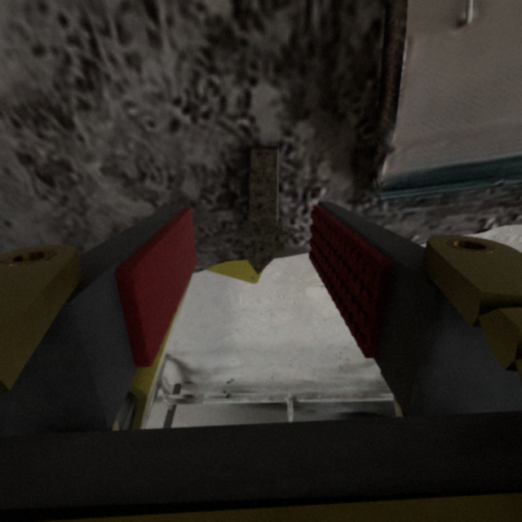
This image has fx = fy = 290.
the speckled scraper lateral displacement from the gripper axis: Right 9mm.
L/R offset from the fingertips to point (472, 62): Right 82mm.
TCP lateral offset to point (502, 154): Right 118mm.
end effector lateral offset to point (415, 180): Right 83mm.
the speckled scraper depth along approach from the jaw tips: 59mm.
point (415, 180) vertical offset from gripper line, tool frame: Up 15mm.
